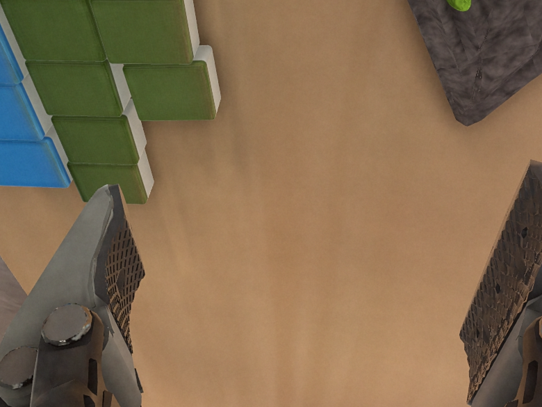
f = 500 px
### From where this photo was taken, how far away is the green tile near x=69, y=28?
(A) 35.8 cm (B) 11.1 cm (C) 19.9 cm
(C) 19.9 cm

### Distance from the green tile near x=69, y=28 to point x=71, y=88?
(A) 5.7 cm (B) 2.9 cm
(B) 2.9 cm

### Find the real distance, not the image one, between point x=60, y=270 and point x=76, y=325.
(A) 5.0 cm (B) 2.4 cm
(B) 2.4 cm

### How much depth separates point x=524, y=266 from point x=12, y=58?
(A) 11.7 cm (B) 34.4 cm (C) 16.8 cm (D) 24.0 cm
(A) 11.7 cm

